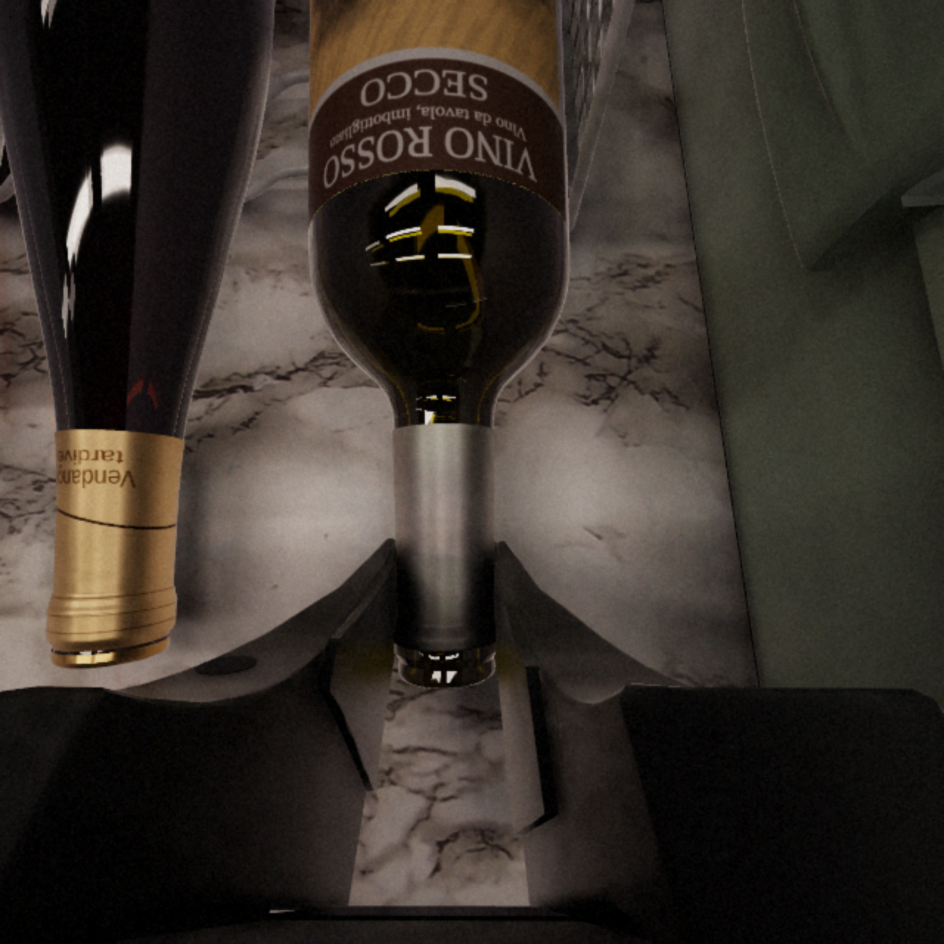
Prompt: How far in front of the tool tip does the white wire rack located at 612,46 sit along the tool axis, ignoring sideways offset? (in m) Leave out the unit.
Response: 0.075

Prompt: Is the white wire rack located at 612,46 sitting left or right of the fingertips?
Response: right

